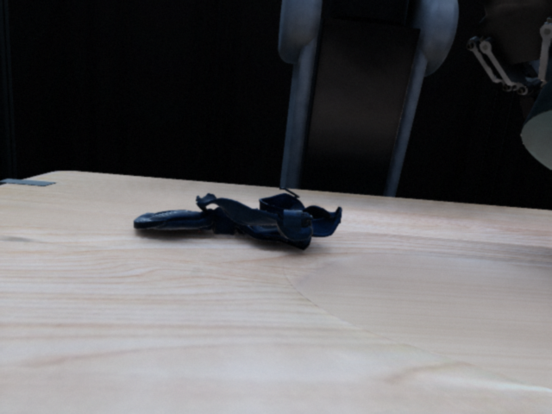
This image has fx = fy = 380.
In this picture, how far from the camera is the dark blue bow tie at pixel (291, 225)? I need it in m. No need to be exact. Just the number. 0.22
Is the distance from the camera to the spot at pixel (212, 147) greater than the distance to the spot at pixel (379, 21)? yes
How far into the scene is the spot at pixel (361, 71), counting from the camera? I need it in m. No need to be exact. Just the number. 0.60
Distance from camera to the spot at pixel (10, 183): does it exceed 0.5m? no
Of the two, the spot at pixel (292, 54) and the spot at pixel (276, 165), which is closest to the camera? spot at pixel (292, 54)
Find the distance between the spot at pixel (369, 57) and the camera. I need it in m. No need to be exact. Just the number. 0.60
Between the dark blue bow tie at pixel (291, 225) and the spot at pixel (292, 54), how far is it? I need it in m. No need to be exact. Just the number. 0.47
